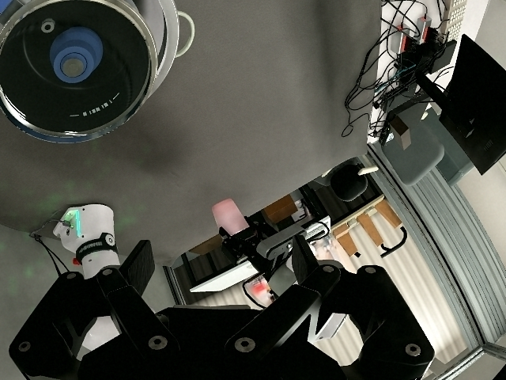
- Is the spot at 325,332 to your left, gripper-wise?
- no
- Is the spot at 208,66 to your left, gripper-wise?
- yes
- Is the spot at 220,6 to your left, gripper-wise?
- yes
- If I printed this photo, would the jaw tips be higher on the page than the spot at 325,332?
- Yes.
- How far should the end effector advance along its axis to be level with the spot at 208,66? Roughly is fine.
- 40 centimeters along the approach axis.
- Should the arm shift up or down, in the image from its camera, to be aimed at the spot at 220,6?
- Shift up, then it points at the spot at 220,6.
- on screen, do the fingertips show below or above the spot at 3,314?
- The fingertips appear above the spot at 3,314 in the photo.
